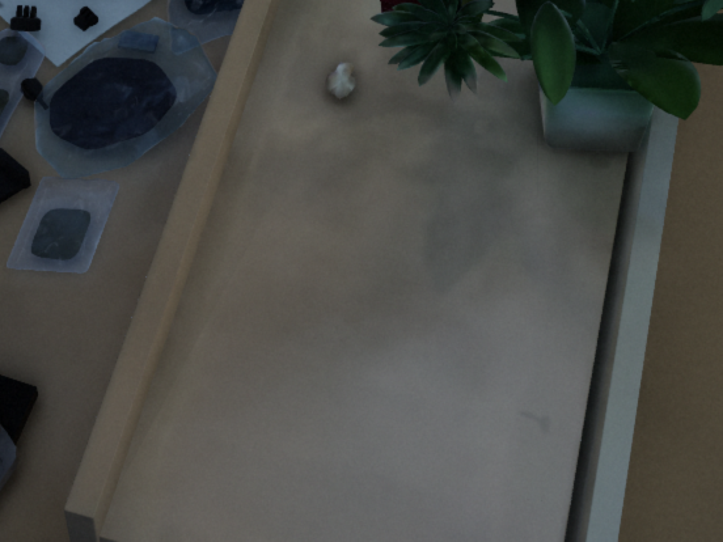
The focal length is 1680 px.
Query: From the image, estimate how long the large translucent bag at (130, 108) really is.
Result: Approximately 17 cm
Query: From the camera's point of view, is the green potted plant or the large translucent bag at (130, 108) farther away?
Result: The large translucent bag
